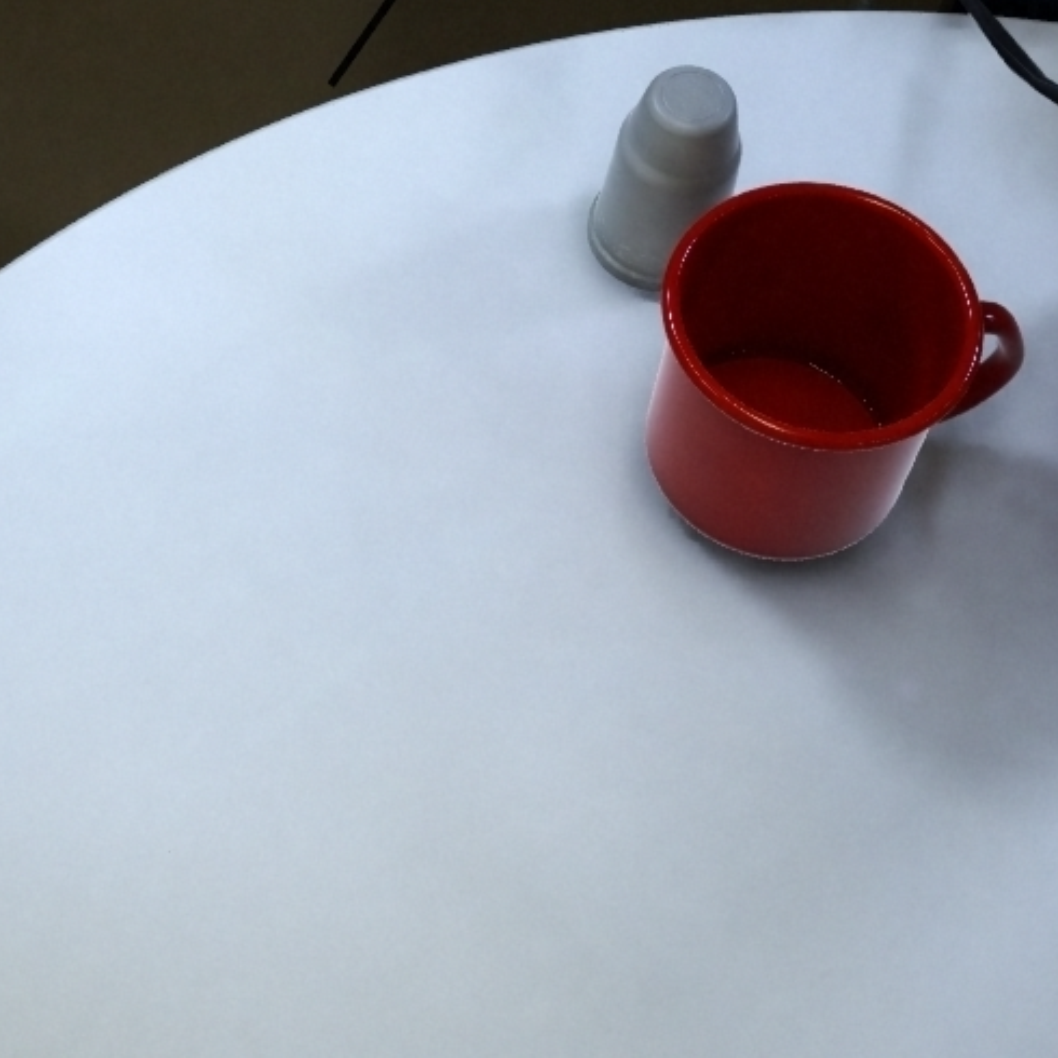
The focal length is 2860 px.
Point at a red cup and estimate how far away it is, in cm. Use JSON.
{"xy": [825, 426], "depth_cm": 88.8}
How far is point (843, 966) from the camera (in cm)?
79.8
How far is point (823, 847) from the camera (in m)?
0.82
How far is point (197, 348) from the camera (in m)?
0.90
